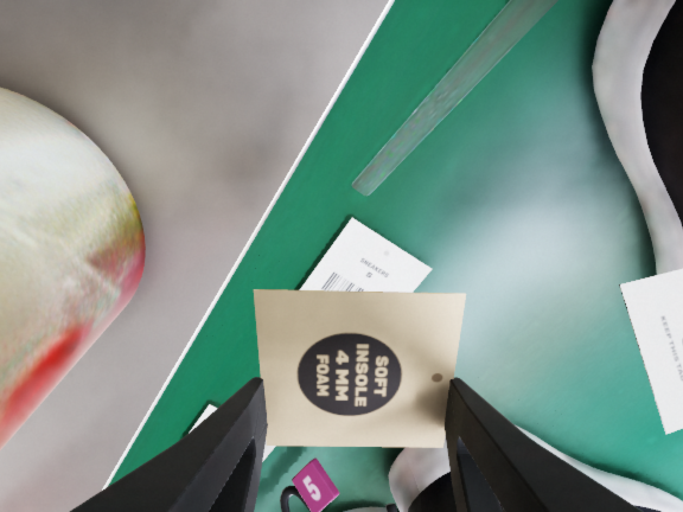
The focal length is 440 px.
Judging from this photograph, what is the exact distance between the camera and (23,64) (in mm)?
156

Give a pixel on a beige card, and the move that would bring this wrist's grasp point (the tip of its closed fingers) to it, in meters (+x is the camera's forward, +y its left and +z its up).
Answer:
(349, 382), offset (-0.005, 0.002, 0.005)

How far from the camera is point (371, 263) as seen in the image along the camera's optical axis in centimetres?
20.5

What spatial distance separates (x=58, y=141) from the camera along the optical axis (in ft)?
0.49

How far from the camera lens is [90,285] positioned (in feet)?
0.47

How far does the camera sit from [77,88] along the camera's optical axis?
0.16m

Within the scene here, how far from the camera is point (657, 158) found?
0.16 metres

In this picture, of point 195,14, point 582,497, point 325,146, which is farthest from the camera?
point 325,146

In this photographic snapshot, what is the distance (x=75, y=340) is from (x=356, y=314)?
0.315ft

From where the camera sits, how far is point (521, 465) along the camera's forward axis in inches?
2.70

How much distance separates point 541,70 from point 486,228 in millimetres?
69

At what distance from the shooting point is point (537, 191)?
192 millimetres

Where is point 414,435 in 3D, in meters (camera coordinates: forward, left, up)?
(0.116, -0.020, -0.048)

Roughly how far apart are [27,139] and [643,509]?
345 millimetres

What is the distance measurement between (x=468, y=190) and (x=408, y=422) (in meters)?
0.11

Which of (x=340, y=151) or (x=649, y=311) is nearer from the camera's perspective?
(x=649, y=311)

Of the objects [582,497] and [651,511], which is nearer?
[582,497]

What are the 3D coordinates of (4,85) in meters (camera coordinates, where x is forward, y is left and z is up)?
(0.159, 0.118, 0.060)
